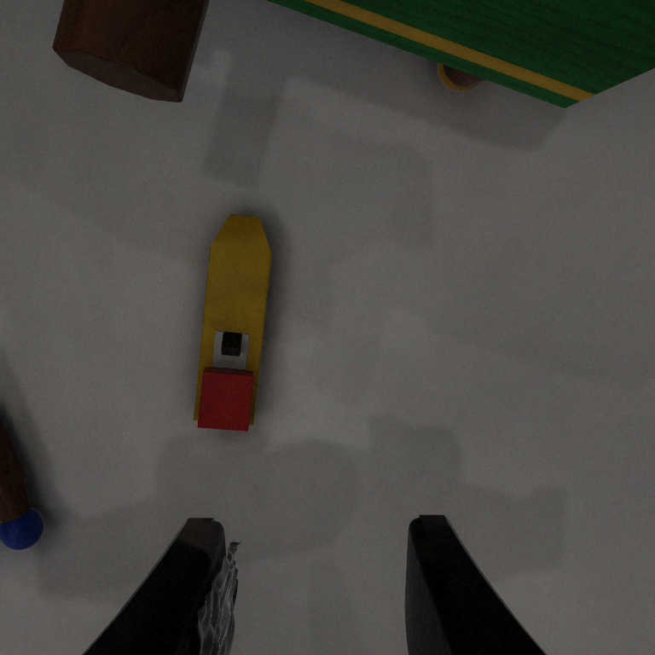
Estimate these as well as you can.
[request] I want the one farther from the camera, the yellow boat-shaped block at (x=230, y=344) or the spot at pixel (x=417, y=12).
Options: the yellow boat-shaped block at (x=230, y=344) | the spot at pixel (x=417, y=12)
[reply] the yellow boat-shaped block at (x=230, y=344)
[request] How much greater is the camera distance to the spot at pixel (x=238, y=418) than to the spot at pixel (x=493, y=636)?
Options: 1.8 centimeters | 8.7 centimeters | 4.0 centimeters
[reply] 8.7 centimeters
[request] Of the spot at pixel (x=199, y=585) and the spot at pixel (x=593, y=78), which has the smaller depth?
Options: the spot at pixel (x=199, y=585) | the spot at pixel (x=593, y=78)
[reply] the spot at pixel (x=199, y=585)
